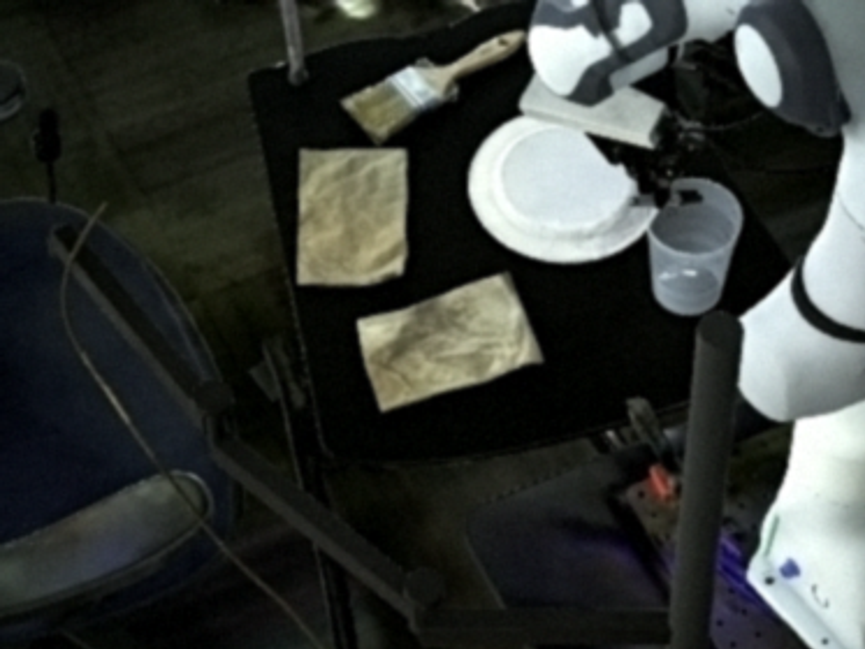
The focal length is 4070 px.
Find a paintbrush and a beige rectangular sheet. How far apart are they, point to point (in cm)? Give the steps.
Paintbrush: at (376, 107), depth ≈ 403.4 cm
Beige rectangular sheet: at (362, 209), depth ≈ 397.1 cm
Offset in the image plane ≈ 10.4 cm
Depth offset = 403.4 − 397.1 = 6.3 cm
Distance = √(offset in the image plane² + depth offset²) = √(10.4² + 6.3²) = 12.2 cm
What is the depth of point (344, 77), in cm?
407.5
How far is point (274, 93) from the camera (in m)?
4.060
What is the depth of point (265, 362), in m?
4.647
